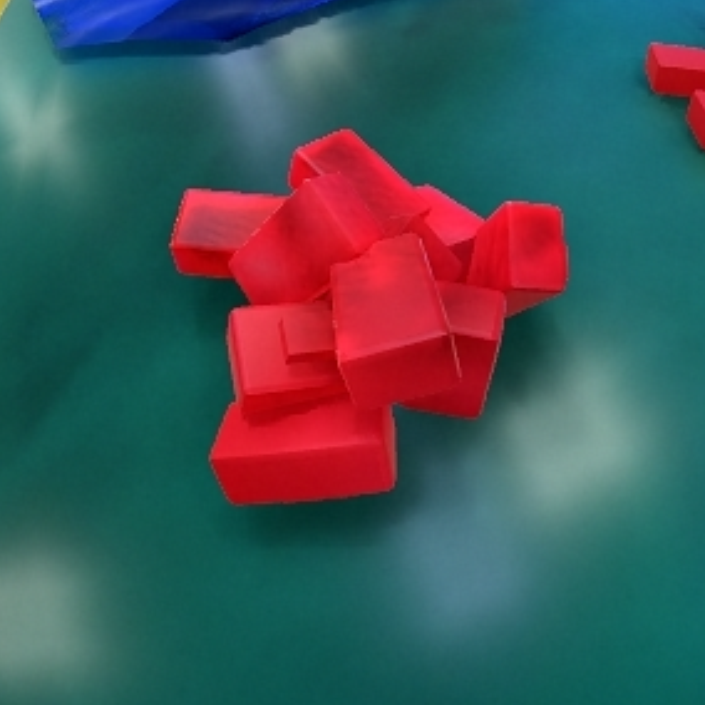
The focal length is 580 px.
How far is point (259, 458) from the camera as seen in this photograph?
0.215 feet

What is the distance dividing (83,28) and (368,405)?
188 mm

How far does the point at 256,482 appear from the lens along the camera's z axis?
0.221 feet

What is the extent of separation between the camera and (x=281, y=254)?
7.5 cm

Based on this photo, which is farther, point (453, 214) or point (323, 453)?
point (453, 214)

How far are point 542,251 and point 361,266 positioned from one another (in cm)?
2.3

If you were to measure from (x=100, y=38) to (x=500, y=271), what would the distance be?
16.5 cm

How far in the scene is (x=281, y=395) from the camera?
6.8 cm

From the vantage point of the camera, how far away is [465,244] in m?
0.081

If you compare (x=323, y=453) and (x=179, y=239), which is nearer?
(x=323, y=453)

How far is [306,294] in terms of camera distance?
76mm

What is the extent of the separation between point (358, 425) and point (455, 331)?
0.051 ft

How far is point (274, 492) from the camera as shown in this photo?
68 millimetres

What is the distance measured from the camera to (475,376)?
7.2 centimetres

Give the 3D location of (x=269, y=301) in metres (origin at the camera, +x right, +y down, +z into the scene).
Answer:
(-0.012, -0.007, 0.080)

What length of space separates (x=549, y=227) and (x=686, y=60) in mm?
82

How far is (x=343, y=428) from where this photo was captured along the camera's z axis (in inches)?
2.60

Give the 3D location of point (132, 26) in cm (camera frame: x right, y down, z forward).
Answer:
(-7.4, -10.5, 16.1)

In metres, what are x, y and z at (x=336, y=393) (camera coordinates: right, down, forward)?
(-0.002, 0.005, 0.072)

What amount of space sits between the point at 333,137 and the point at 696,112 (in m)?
0.080
